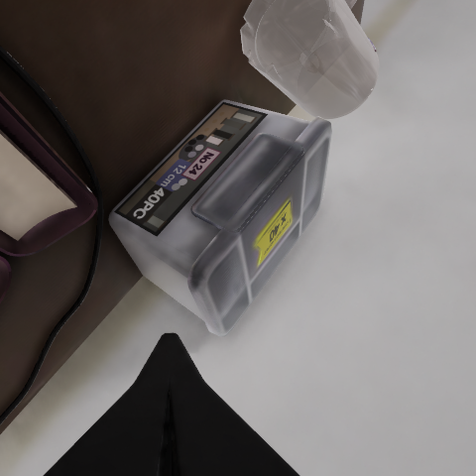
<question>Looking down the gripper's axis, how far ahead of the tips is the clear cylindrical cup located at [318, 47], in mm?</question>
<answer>154</answer>
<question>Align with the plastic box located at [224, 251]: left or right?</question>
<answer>right</answer>
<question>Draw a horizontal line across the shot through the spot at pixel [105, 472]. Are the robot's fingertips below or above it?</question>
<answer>Above</answer>
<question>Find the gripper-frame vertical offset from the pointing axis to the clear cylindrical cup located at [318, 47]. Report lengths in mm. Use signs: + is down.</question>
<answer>-91</answer>
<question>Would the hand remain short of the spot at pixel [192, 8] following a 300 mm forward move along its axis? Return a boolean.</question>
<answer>False</answer>
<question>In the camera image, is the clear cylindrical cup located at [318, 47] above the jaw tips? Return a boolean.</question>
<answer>True</answer>
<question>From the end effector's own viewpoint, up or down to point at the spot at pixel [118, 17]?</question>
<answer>up</answer>
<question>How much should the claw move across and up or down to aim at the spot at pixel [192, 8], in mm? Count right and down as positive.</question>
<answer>[16, -111]</answer>
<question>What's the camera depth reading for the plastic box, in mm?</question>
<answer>190</answer>
